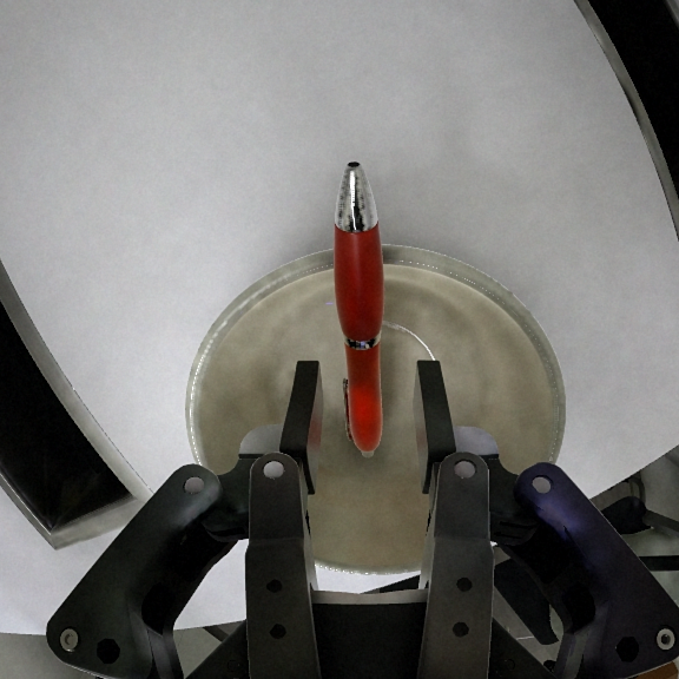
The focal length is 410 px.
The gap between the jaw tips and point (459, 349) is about 53 mm.
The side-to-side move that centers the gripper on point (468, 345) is 41 mm right.
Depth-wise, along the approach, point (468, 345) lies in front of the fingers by 33 mm.
